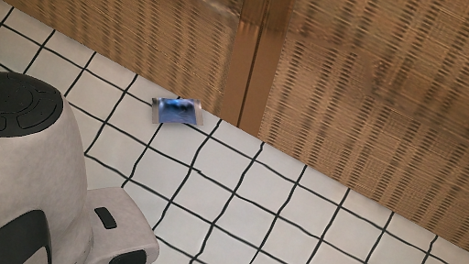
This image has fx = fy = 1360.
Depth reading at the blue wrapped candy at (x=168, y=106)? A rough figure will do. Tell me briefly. About 1.3 m.
